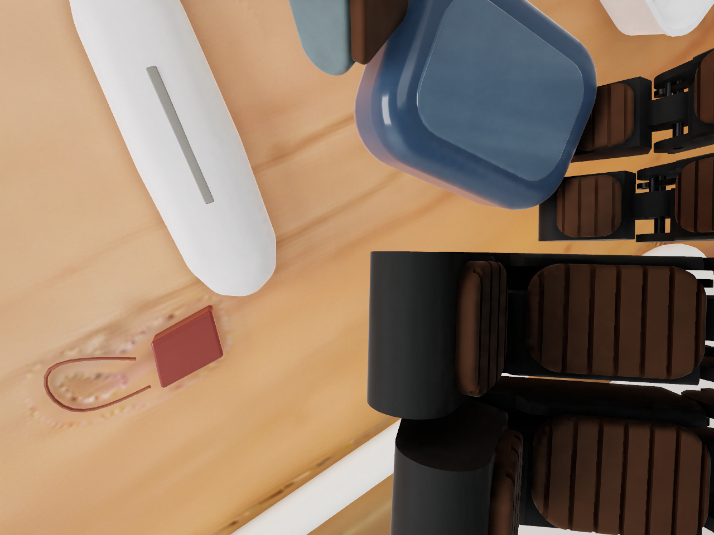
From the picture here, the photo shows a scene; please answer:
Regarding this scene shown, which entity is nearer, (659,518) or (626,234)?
(659,518)

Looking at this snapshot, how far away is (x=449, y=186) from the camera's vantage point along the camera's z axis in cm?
10.5

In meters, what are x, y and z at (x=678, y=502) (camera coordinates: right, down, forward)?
(0.049, 0.036, 0.057)

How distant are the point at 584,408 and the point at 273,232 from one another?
0.114 metres

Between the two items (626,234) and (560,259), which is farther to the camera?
(626,234)

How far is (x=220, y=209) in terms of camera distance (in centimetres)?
13.1

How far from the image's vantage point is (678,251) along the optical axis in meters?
0.214

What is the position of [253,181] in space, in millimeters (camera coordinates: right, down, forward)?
(-38, -31, 137)

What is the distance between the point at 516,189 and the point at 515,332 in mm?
53

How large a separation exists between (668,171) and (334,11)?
0.319 feet

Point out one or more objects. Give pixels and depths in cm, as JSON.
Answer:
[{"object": "dark red block", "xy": [175, 353], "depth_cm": 14.7}, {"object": "white thermometer", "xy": [154, 108], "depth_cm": 11.9}]

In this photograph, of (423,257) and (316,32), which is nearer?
(423,257)

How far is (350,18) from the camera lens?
0.070m

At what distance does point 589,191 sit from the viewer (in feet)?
0.359

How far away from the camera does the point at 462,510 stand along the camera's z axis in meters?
0.040

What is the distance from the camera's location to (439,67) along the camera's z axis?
0.086m

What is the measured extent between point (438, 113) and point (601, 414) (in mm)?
69

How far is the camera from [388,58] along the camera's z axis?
8.5 centimetres
